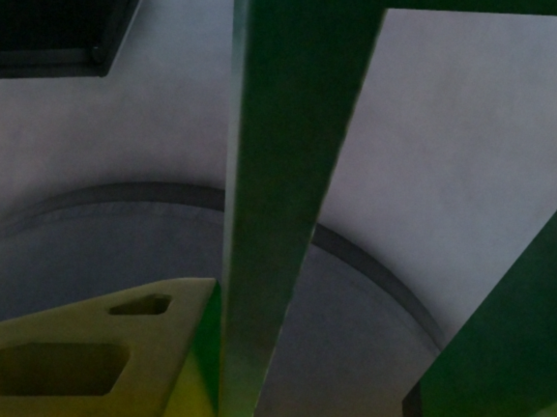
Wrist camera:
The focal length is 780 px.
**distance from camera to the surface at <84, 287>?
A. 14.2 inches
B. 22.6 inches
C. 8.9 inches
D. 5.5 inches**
C

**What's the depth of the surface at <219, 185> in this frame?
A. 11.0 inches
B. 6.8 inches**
A

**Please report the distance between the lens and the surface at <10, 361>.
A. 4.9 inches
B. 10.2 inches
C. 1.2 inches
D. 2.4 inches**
D

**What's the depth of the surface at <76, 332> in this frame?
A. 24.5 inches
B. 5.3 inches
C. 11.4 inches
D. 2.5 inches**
D

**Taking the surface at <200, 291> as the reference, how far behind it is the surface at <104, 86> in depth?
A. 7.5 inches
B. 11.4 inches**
A

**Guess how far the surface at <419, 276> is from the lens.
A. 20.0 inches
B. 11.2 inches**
B

